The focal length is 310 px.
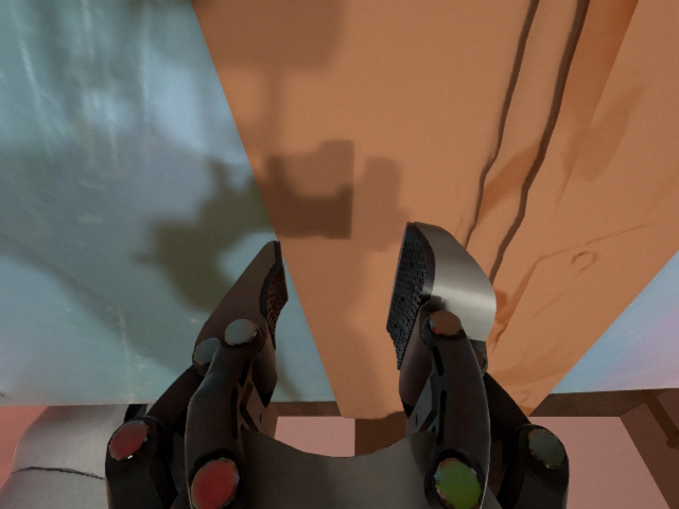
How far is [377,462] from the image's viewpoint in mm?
61

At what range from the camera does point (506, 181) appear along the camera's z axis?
16.0 cm

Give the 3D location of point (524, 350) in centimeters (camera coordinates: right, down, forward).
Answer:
(16.8, 8.7, 28.2)

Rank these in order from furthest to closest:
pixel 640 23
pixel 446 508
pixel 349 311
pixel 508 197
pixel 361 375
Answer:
pixel 361 375
pixel 349 311
pixel 508 197
pixel 640 23
pixel 446 508

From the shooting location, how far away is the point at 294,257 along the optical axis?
207 millimetres

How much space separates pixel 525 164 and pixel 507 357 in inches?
8.28

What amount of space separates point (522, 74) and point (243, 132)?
12.3 cm

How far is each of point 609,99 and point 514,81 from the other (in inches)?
1.76

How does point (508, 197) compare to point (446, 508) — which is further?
point (508, 197)

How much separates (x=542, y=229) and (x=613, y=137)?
56 millimetres

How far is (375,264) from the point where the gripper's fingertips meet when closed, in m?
0.08

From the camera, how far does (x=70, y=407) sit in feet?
1.64

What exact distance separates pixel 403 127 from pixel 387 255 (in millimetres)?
83

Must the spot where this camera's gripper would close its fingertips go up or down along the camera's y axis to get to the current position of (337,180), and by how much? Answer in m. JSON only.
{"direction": "up", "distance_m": 0.036}

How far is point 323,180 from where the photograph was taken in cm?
16.4

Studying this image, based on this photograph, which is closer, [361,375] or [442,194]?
[442,194]

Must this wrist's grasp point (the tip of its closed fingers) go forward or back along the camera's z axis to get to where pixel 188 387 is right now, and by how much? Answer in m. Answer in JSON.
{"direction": "back", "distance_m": 0.047}

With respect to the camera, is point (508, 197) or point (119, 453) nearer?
point (119, 453)

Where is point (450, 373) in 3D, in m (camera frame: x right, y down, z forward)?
(0.024, 0.026, 0.068)

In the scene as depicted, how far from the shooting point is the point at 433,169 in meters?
0.16

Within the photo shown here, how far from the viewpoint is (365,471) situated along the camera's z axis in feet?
0.20

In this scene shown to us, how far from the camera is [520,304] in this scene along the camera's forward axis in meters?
0.23

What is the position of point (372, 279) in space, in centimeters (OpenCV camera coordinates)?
(2.4, 1.8, 22.0)

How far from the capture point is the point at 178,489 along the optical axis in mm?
67

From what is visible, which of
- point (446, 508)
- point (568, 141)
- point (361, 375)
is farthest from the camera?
point (361, 375)

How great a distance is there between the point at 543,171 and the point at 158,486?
188mm

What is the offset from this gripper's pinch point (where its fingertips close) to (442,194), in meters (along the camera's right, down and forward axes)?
(0.055, -0.029, 0.036)
